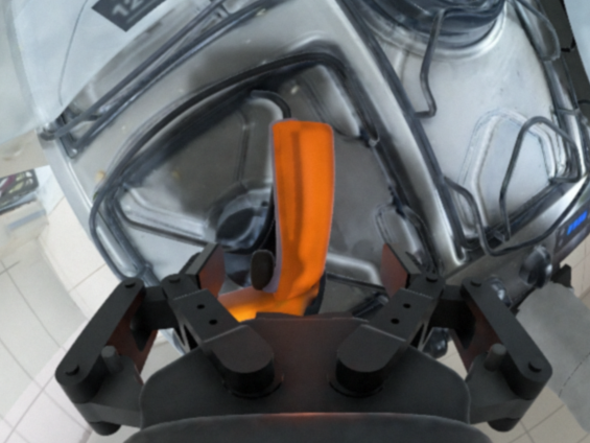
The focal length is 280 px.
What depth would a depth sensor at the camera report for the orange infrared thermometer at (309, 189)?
roughly 14.5 cm
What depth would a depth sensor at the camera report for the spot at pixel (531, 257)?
roughly 22.3 cm
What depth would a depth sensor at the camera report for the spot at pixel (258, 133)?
roughly 20.2 cm
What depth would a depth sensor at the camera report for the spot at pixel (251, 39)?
roughly 17.4 cm
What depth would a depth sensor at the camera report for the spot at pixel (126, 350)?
roughly 7.6 cm
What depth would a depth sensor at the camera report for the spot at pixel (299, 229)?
roughly 15.0 cm
